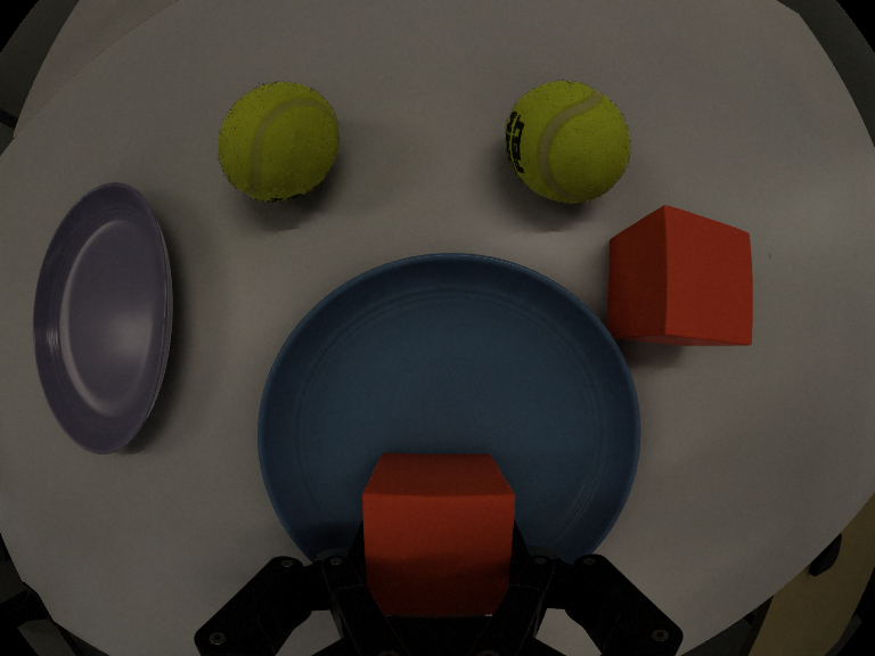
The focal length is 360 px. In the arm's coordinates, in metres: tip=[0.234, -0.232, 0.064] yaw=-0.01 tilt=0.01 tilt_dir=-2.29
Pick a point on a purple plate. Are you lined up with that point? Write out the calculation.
Purple plate: pixel (124, 359)
Where the gripper would land: (438, 515)
Error right in the image ≈ -0.226 m
Error up in the image ≈ 0.083 m
Image right, in the arm's axes = (cos(yaw), sin(yaw)) = (cos(-0.01), sin(-0.01)) = (1.000, -0.010)
Image up, in the arm's axes = (-sin(yaw), cos(yaw)) = (0.010, 1.000)
Move = error right · image right + error up · image up = -0.226 · (1.000, -0.010) + 0.083 · (0.010, 1.000) = (-0.225, 0.085) m
New position = tip + move = (0.234, -0.232) + (-0.225, 0.085) = (0.009, -0.147) m
Length of the move = √((-0.225)² + 0.085²) = 0.241 m
Lined up (within 0.02 m)? 0.241 ≥ 0.02, so no
